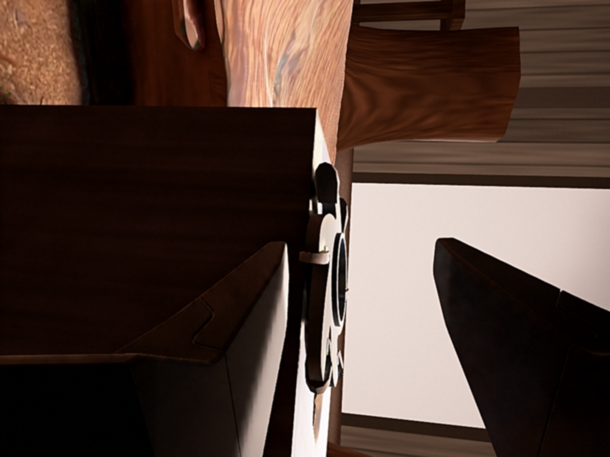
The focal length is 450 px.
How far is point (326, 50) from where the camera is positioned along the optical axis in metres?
0.55

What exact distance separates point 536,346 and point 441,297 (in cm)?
3.8

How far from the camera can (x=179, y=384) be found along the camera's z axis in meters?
0.05

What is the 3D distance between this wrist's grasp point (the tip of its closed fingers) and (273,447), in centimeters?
5.9

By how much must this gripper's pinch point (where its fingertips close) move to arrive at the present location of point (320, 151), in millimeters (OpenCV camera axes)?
(-8, -38, 61)

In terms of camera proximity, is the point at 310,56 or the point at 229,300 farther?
the point at 310,56

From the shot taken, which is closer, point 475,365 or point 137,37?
point 475,365

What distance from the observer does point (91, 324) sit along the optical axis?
0.14m

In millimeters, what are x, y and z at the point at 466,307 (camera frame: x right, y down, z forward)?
(32, 16, 90)

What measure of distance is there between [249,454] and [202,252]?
0.08m

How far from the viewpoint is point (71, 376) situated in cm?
3.8

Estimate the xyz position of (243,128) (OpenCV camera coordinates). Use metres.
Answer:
(-0.023, -0.037, 0.165)

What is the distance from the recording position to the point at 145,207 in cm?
15.8

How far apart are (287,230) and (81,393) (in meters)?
0.11

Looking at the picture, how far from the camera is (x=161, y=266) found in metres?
0.15

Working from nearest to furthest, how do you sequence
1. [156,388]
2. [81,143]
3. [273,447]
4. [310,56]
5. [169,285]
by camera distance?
[156,388]
[273,447]
[169,285]
[81,143]
[310,56]

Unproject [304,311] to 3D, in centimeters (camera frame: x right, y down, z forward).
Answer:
(0.0, 2.6, 14.2)

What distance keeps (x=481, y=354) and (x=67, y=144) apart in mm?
163

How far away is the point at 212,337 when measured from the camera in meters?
0.06

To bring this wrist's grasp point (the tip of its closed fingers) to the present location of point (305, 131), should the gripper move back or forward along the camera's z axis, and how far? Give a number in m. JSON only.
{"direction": "forward", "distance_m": 0.049}

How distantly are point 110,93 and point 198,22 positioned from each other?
5.62 inches

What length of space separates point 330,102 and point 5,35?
42.0 cm

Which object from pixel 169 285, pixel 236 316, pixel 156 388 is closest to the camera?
pixel 156 388

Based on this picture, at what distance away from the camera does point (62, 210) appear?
0.16m

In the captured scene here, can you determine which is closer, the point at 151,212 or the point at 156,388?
the point at 156,388

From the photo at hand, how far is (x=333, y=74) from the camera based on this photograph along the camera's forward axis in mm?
614

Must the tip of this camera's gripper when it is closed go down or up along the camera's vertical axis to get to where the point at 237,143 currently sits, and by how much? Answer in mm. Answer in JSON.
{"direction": "up", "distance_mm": 39}
